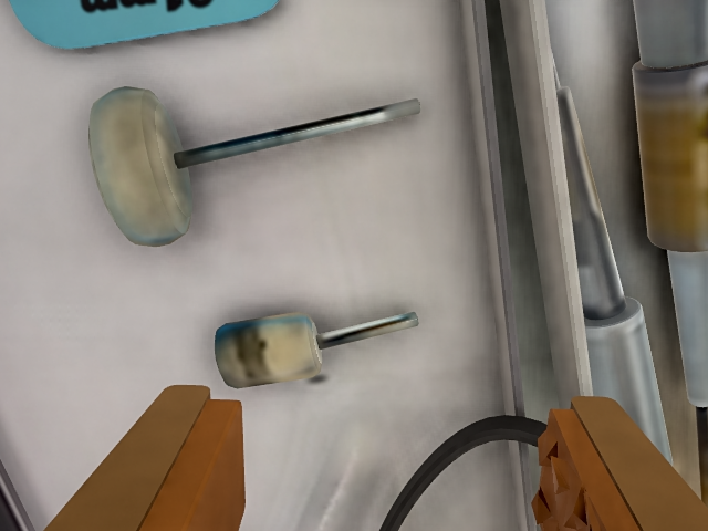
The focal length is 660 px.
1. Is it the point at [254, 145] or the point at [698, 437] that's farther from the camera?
The point at [698, 437]
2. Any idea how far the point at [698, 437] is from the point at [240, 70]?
~9.8 cm
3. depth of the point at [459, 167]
~10.2 cm
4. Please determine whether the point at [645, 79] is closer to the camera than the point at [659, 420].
Yes
